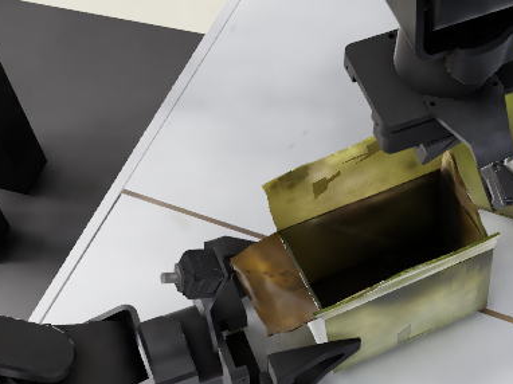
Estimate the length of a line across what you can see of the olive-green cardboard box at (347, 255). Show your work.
True size ≈ 17.2 cm
Edge pixels: (250, 299), (473, 200)
Size in pixels = sqrt((473 - 250)^2 + (299 - 200)^2) = 244 px
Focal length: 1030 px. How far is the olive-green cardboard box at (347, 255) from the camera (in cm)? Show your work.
Distance = focal length * true size / size in pixels = 1030 * 17.2 / 244 = 72.6 cm
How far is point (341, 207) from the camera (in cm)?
75.3
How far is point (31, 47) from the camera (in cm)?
128.0
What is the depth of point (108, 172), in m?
1.159
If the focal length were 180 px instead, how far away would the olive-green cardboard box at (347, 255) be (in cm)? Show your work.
Distance = focal length * true size / size in pixels = 180 * 17.2 / 244 = 12.7 cm
